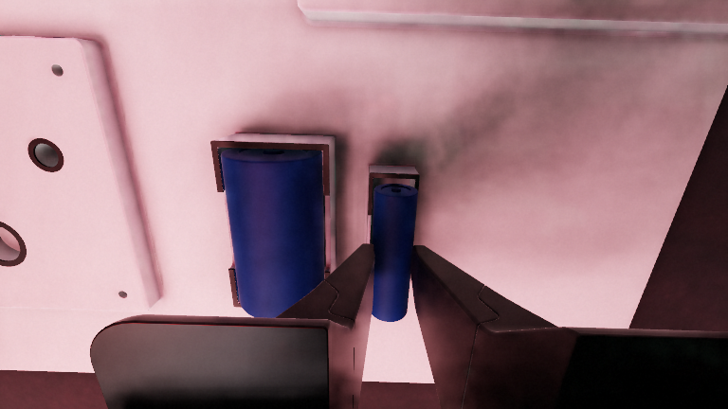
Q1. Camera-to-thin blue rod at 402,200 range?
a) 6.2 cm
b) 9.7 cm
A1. b

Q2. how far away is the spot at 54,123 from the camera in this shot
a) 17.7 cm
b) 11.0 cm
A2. b

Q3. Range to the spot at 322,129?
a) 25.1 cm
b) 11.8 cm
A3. b

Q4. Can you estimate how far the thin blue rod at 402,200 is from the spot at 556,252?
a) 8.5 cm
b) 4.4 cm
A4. a

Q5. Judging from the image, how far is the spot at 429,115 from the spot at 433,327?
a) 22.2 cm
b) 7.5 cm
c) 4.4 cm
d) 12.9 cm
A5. b

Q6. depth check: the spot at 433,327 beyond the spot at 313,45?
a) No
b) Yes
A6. a

